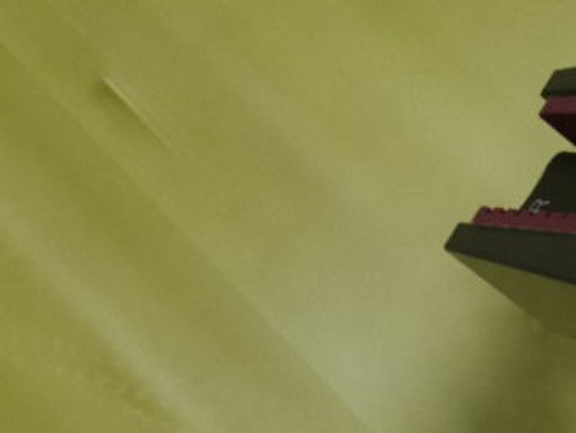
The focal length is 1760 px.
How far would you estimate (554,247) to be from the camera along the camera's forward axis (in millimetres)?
220

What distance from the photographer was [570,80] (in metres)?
0.246

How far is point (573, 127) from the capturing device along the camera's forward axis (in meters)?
0.246

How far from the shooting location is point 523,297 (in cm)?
24.3

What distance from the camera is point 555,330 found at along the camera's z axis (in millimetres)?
251

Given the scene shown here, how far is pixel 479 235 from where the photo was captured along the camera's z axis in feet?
0.786
